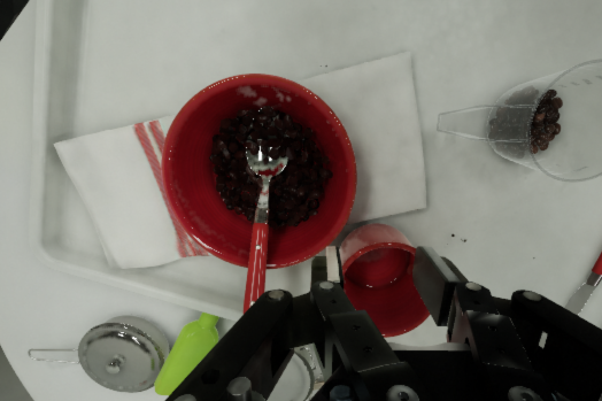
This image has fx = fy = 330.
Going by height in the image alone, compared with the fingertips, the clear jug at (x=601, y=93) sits higher.
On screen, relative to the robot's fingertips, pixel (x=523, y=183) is higher.
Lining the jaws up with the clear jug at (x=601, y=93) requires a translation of 19 cm to the right and 8 cm up.
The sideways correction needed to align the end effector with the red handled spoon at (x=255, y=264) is 8 cm to the left.
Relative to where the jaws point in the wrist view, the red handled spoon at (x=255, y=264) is 6 cm down.
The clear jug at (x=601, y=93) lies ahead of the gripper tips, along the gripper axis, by 12 cm.
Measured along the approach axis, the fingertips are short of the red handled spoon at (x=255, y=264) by 11 cm.
